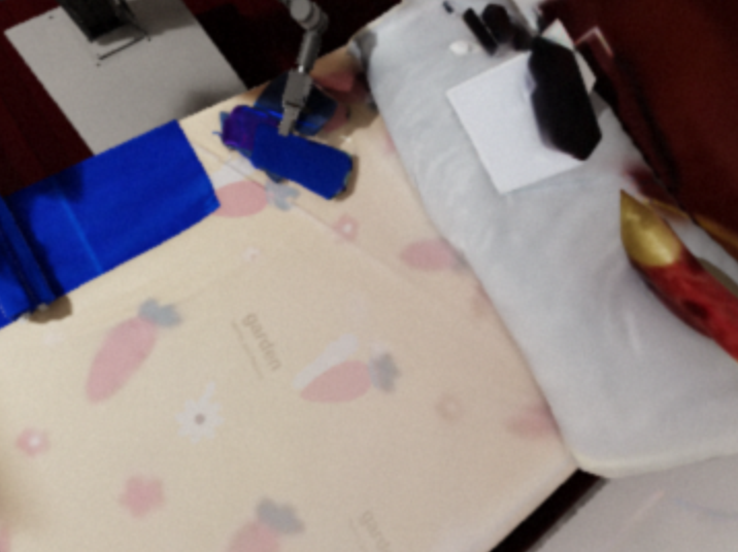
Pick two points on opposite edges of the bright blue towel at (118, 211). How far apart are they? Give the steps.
True size ≈ 29.5 cm
Edges: (90, 158), (140, 254)
Apparent size = √((140 - 90)² + (254 - 158)²) = 108 px
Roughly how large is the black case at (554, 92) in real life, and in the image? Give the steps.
True size ≈ 37.0 cm
Edges: (535, 35), (578, 160)
Apparent size = √((578 - 535)² + (160 - 35)²) = 132 px
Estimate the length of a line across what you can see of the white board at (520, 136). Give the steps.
True size ≈ 34.3 cm
Edges: (486, 72), (543, 179)
Apparent size = √((543 - 486)² + (179 - 72)²) = 121 px
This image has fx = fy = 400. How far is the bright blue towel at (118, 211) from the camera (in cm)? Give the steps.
Depth = focal length × true size / apparent size = 400 × 29.5 / 108 = 109.3 cm
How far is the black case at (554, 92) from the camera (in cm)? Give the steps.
Depth = focal length × true size / apparent size = 400 × 37.0 / 132 = 112.1 cm
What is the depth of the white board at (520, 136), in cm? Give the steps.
Depth = focal length × true size / apparent size = 400 × 34.3 / 121 = 113.4 cm
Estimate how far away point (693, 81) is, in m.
1.06
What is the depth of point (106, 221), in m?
1.05
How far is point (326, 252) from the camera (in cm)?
116.4
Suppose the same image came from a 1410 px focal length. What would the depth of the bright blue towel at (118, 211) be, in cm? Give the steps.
Depth = focal length × true size / apparent size = 1410 × 29.5 / 108 = 385.1 cm
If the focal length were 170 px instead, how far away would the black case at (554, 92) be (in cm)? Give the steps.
Depth = focal length × true size / apparent size = 170 × 37.0 / 132 = 47.7 cm
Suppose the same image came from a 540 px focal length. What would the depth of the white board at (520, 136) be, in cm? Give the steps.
Depth = focal length × true size / apparent size = 540 × 34.3 / 121 = 153.1 cm
